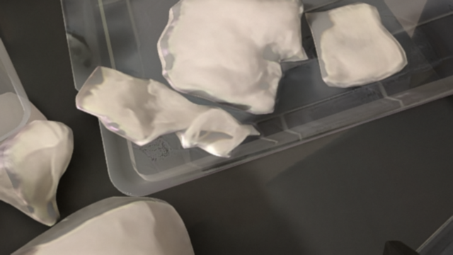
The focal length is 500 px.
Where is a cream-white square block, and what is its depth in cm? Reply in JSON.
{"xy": [363, 45], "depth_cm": 36.9}
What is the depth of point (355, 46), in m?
0.369
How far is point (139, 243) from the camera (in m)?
0.284
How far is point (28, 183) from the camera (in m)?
0.341
